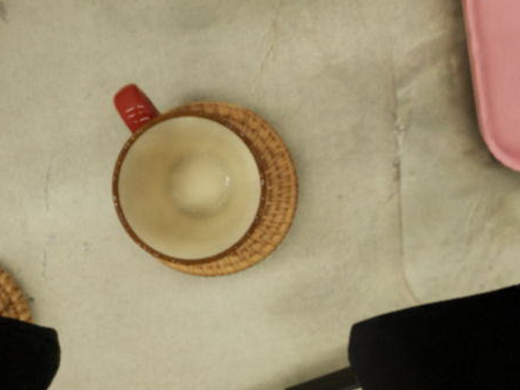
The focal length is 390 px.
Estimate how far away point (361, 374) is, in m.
0.108
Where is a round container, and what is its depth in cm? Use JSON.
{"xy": [205, 166], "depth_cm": 20.9}
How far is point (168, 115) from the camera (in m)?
0.157
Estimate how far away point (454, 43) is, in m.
0.209
